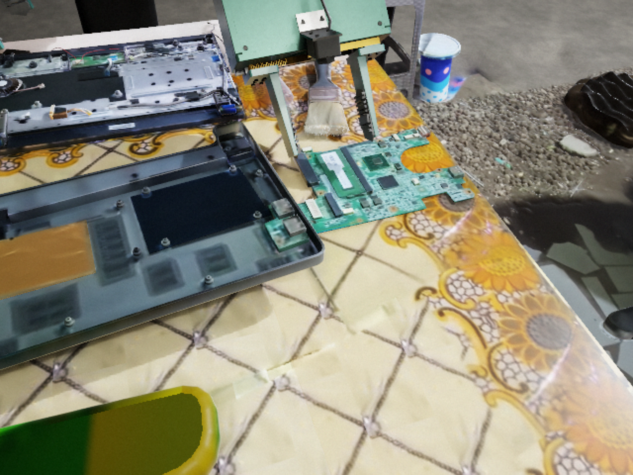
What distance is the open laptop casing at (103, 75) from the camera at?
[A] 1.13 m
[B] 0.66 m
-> [B]
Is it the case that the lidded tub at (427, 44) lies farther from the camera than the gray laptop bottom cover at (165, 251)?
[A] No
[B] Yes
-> [B]
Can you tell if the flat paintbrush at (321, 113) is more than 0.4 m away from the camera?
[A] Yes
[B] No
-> [A]
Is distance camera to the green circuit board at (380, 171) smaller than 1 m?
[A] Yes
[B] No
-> [A]
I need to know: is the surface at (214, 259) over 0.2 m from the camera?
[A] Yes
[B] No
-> [A]
